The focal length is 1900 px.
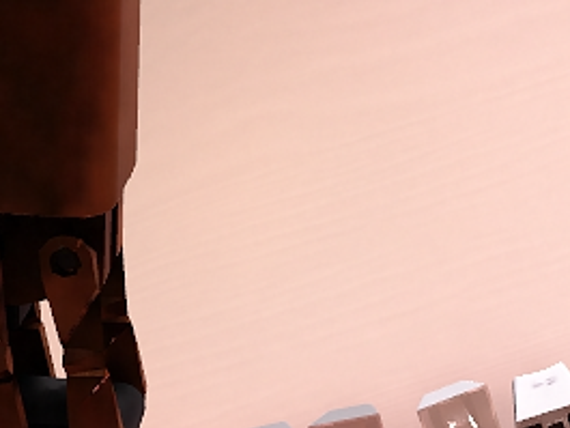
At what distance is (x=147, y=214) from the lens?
0.617 m

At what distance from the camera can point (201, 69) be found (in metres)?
0.689

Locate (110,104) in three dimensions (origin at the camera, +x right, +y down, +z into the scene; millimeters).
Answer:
(-32, -20, 345)

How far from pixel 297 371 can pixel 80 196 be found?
18.9 cm

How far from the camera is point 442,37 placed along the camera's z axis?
2.155 feet

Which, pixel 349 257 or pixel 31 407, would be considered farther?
pixel 349 257

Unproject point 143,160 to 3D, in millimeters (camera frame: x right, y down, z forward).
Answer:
(-48, -18, 646)

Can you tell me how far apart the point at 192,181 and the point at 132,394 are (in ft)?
0.792

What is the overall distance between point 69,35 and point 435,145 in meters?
0.278

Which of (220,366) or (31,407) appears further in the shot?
(220,366)

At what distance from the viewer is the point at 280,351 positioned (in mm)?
535

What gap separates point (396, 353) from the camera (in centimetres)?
51.9

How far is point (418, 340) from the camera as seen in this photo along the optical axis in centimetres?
52.1

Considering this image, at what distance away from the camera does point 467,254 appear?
54.8 cm

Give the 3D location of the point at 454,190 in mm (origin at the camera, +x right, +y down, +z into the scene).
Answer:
(51, -7, 577)

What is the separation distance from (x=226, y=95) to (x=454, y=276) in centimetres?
15.5

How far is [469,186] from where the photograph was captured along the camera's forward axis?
57.6 cm

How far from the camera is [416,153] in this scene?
60.0cm

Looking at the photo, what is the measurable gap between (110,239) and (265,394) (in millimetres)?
156

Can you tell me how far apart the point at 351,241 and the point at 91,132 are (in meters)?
0.234
